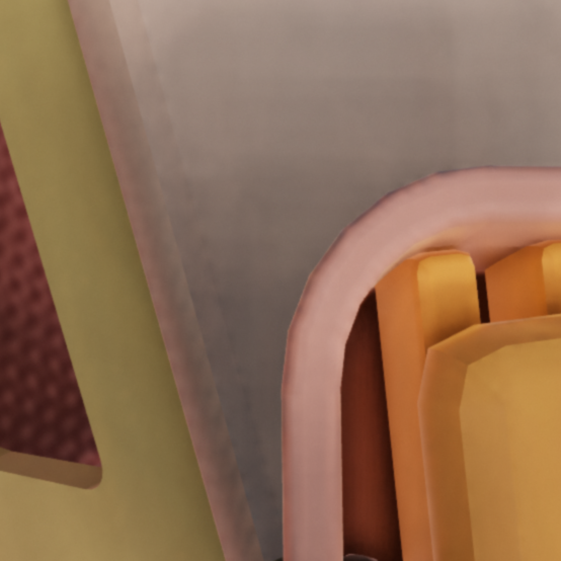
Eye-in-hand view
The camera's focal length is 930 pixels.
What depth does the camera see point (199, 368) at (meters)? Around 0.146 m.
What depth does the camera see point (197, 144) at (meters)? Around 0.141 m.
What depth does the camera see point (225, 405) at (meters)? Around 0.146 m.
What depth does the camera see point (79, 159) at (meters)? Around 0.164 m.
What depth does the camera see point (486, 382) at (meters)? Around 0.080 m.
